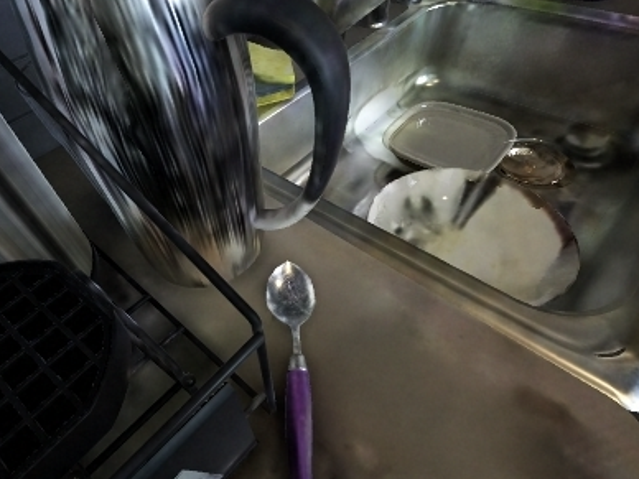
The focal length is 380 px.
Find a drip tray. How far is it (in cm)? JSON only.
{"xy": [46, 471], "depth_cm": 12.8}
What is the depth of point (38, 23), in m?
0.153
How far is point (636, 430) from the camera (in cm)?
21.2
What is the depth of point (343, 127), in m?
0.189
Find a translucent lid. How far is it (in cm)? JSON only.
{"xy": [447, 140], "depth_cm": 55.1}
